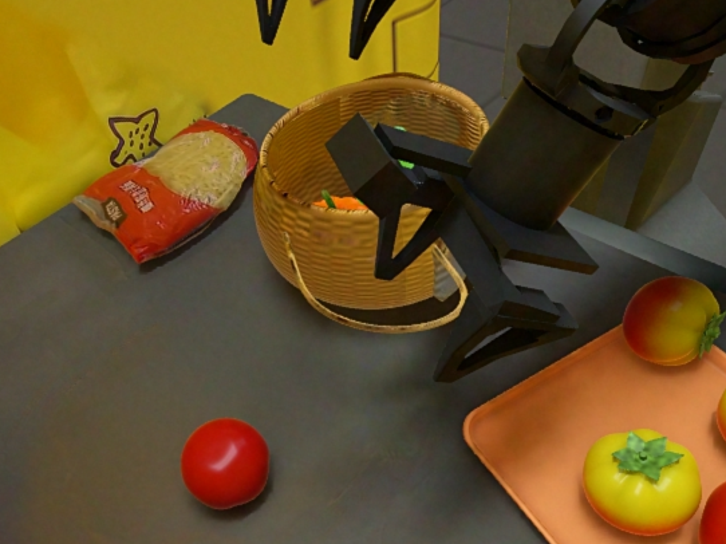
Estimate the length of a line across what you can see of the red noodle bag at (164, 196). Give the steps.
Physical size ~ 21.7 cm
Edges: (108, 230), (257, 141)
Size in pixels = sqrt((257 - 108)**2 + (230 - 141)**2) = 174 px
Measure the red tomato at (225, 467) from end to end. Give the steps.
Physical size ~ 7.0 cm
Edges: (225, 418), (225, 508)
Size in pixels = 508 - 418 = 90 px
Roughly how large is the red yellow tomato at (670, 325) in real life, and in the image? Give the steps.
Physical size ~ 7.1 cm
Edges: (657, 364), (688, 277)
Size in pixels = sqrt((688 - 657)**2 + (364 - 277)**2) = 92 px
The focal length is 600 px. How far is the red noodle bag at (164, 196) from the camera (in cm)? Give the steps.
Depth = focal length * physical size / size in pixels = 600 * 21.7 / 174 = 74.8 cm
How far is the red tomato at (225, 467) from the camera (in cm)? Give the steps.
Depth = focal length * physical size / size in pixels = 600 * 7.0 / 90 = 46.7 cm
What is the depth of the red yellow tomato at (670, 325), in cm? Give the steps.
Depth = focal length * physical size / size in pixels = 600 * 7.1 / 92 = 46.3 cm
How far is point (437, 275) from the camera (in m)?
0.494
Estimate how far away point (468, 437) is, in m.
0.481
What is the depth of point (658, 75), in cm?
61.3
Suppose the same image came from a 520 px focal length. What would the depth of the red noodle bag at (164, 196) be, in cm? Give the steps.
Depth = focal length * physical size / size in pixels = 520 * 21.7 / 174 = 64.9 cm
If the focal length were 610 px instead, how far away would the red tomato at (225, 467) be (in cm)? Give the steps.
Depth = focal length * physical size / size in pixels = 610 * 7.0 / 90 = 47.4 cm
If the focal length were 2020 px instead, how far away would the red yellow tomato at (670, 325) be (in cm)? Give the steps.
Depth = focal length * physical size / size in pixels = 2020 * 7.1 / 92 = 155.9 cm
